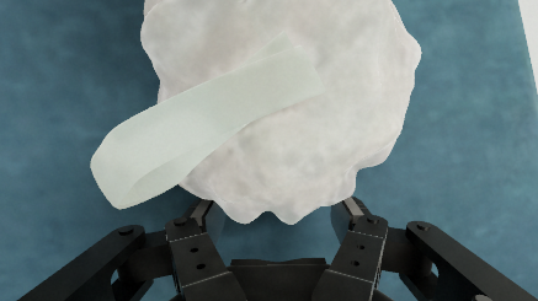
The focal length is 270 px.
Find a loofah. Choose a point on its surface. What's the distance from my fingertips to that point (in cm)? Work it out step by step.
Where the fingertips would meet: at (277, 205), depth ≈ 15.4 cm
Loofah: at (243, 117), depth ≈ 7.6 cm
Forward = object depth - fingertip depth = 7.6 - 15.4 = -7.8 cm
Right of the fingertips ≈ -0.7 cm
Down from the fingertips ≈ -3.3 cm
Distance = sqrt(forward^2 + right^2 + down^2) = sqrt((-7.8)^2 + (-0.7)^2 + (-3.3)^2) = 8.5 cm
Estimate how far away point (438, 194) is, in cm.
21.7
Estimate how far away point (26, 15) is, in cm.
19.8
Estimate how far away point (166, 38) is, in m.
0.085
